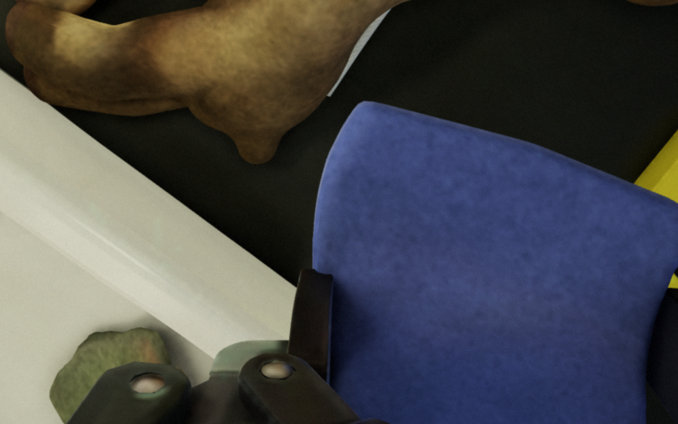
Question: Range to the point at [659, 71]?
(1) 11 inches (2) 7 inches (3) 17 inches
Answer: (1) 11 inches

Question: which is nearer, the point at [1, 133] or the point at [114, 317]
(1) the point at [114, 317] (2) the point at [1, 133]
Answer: (2) the point at [1, 133]

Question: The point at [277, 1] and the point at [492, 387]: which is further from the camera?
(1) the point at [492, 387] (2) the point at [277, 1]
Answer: (2) the point at [277, 1]

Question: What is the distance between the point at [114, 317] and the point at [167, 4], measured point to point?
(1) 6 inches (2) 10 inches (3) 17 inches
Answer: (1) 6 inches

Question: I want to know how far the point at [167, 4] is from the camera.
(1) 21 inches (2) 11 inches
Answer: (2) 11 inches

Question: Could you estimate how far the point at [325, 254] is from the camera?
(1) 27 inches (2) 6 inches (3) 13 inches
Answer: (2) 6 inches

